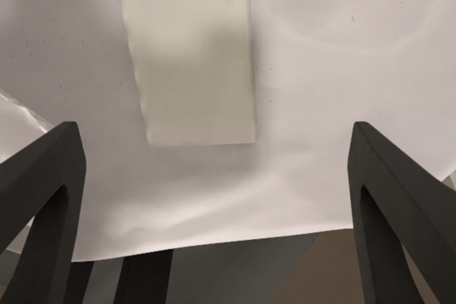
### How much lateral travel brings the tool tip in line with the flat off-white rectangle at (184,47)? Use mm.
14 mm left

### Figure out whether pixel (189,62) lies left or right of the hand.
left

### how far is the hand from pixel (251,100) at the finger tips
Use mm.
approximately 80 mm

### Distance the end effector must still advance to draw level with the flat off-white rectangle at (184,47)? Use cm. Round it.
approximately 7 cm

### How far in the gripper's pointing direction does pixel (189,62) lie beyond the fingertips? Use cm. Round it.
approximately 7 cm

